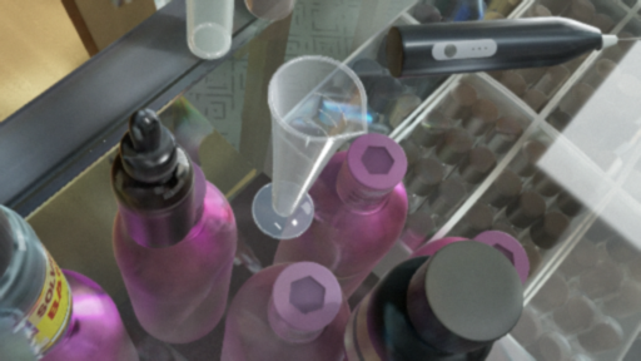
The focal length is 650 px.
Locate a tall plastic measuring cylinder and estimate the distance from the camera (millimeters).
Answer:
(316, 95), 261 millimeters

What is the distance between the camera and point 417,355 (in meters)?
0.24

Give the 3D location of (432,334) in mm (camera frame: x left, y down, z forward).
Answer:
(-39, 53, 226)

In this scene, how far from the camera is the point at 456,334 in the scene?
0.705 feet

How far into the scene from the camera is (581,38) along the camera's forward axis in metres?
0.39

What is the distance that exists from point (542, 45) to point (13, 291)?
30.5 cm

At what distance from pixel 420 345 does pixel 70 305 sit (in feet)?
0.51

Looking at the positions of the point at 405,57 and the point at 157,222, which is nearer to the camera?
the point at 157,222

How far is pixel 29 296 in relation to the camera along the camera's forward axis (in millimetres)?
230

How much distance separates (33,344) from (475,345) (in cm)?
17.5

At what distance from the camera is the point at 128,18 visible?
0.47m

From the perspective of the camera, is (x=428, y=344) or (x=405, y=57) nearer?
(x=428, y=344)

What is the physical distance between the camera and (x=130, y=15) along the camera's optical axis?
1.552 ft

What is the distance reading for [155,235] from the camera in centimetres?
29.7

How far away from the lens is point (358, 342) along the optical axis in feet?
0.92

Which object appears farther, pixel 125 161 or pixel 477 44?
pixel 477 44

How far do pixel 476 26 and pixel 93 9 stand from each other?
0.25m

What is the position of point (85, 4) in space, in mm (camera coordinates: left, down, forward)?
(154, -115, 424)
